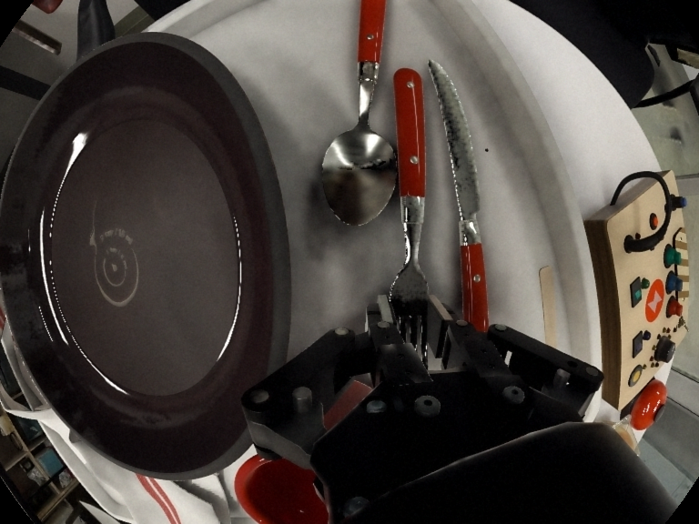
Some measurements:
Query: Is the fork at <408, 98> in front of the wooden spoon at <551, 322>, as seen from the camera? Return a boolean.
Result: true
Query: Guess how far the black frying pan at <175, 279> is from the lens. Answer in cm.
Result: 16.4
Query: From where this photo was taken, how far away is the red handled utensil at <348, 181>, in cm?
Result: 15.3
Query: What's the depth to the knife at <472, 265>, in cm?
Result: 15.6
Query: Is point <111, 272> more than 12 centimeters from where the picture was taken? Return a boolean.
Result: true
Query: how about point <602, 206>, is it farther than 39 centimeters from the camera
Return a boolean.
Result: false
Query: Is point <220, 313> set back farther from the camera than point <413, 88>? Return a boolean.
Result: true
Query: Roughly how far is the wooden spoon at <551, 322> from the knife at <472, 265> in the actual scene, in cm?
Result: 8.8
